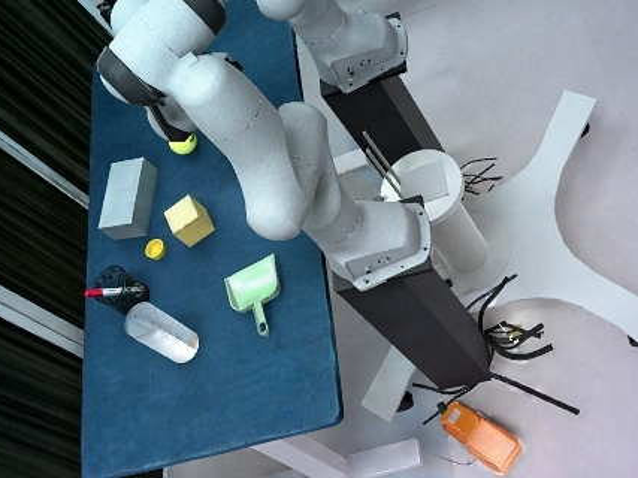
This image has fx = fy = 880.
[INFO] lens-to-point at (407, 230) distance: 5.6 feet
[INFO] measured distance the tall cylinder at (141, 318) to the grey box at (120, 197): 1.3 feet
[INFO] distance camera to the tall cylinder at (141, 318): 6.0 feet
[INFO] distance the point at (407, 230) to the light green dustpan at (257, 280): 1.2 feet
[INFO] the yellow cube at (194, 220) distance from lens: 6.4 feet
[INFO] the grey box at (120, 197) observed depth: 6.9 feet
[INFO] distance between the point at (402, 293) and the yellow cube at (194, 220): 1.6 feet
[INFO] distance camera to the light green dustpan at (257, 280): 6.2 feet
